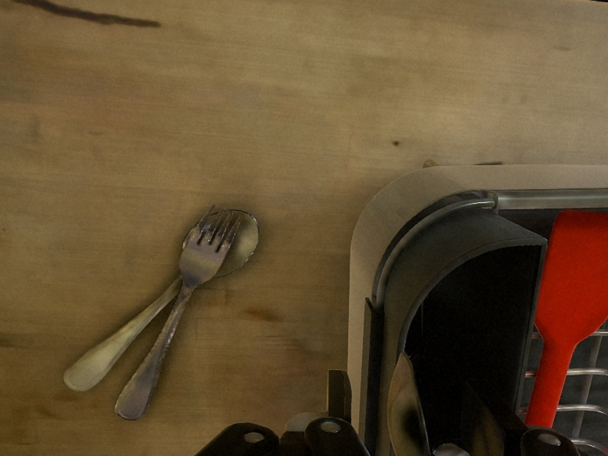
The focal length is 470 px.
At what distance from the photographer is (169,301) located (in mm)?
327

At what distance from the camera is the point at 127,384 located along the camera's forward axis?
1.150 ft

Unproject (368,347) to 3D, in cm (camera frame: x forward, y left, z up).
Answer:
(21.8, -3.0, -5.6)

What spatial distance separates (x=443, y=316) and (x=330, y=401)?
0.14m

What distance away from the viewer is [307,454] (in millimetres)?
111

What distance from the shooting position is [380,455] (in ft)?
0.72

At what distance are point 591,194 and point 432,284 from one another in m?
0.09

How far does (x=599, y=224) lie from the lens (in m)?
0.28

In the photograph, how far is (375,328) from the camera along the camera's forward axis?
8.36 inches

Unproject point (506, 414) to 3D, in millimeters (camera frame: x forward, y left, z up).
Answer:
(130, -57, -52)

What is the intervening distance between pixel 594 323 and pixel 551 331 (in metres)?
0.03

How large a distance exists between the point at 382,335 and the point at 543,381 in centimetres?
16.4

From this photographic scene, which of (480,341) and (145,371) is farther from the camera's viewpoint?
(145,371)

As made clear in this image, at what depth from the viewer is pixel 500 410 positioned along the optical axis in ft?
0.43

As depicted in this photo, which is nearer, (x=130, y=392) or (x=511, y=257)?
(x=511, y=257)

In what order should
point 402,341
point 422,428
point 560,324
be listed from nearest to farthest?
point 422,428 < point 402,341 < point 560,324

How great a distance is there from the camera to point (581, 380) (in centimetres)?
34.5
